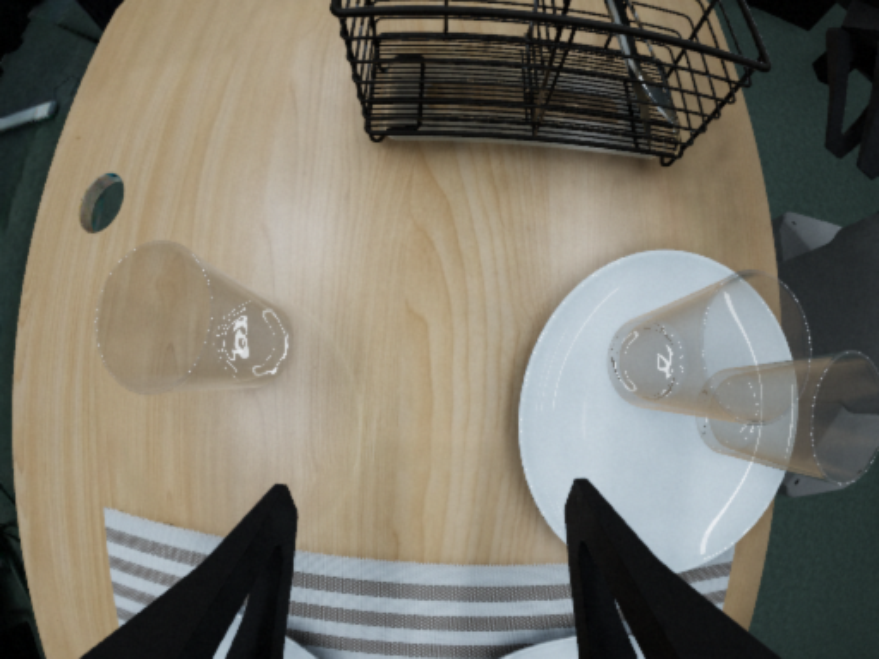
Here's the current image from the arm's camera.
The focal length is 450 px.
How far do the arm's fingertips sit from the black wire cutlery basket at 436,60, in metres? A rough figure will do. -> From the fingertips, the distance to the black wire cutlery basket at 436,60 comes to 0.18 metres.
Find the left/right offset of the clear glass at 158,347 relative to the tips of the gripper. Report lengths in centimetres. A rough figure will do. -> Seen from the wrist camera, the clear glass at 158,347 is offset from the fingertips by 14 centimetres to the left.
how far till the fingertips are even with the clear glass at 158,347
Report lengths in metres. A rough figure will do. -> The gripper's remaining advance to be level with the clear glass at 158,347 is 0.09 metres.
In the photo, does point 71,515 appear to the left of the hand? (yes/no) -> yes
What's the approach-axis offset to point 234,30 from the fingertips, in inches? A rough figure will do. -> The axial distance from the jaws to point 234,30 is 12 inches.
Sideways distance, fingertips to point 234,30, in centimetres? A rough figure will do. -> The lateral move that lines the hand up with point 234,30 is 17 centimetres to the left.
